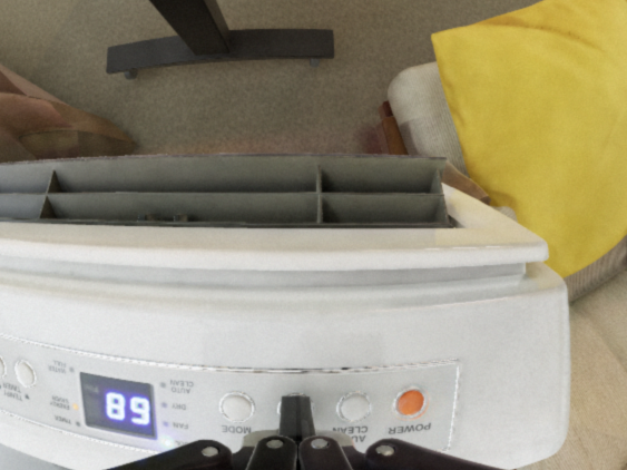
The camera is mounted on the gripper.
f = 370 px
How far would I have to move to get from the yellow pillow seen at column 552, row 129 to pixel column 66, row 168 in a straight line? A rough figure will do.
approximately 51 centimeters
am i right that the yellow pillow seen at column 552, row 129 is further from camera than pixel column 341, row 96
no
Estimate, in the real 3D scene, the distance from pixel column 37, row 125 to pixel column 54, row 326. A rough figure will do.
approximately 53 centimeters
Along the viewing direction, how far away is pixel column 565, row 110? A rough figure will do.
approximately 37 centimeters
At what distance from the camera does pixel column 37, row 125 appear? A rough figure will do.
approximately 48 centimeters
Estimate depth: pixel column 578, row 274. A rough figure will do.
approximately 58 centimeters
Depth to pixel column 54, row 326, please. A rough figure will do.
approximately 14 centimeters
